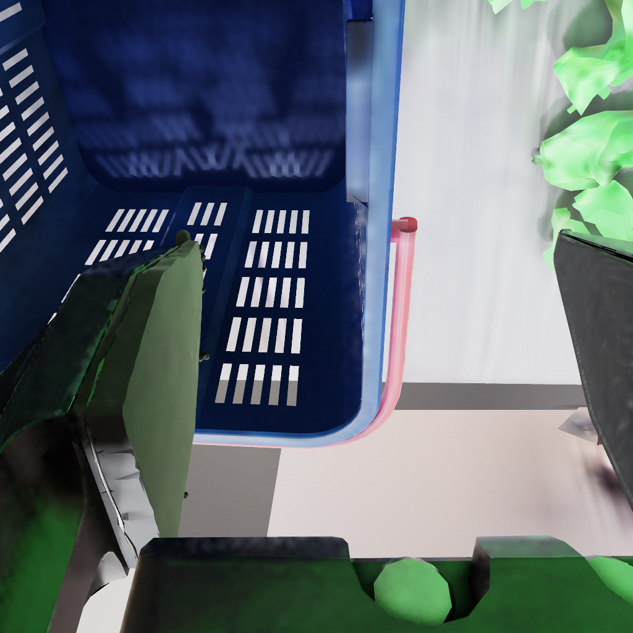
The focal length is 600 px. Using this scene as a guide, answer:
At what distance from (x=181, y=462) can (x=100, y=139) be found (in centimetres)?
25.6

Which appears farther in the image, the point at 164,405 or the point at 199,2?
the point at 199,2

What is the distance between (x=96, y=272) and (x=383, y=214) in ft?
0.27

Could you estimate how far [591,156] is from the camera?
0.844 ft

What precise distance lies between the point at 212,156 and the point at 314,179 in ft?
0.17

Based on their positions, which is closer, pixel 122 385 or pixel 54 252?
pixel 122 385

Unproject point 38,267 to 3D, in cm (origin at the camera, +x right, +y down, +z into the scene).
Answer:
(-12.4, -2.2, 26.7)

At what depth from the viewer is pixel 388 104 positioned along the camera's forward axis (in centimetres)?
12.5

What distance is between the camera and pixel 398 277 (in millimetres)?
159

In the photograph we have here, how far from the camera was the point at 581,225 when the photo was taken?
30.4cm

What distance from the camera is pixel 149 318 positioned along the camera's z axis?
69 millimetres

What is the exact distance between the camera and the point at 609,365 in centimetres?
8.3

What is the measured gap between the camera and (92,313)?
6.8 centimetres

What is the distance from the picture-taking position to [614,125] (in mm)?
257

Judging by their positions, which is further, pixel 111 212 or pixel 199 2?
pixel 111 212

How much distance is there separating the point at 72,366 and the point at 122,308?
0.01 m

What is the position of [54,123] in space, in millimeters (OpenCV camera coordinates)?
(-122, -90, 279)
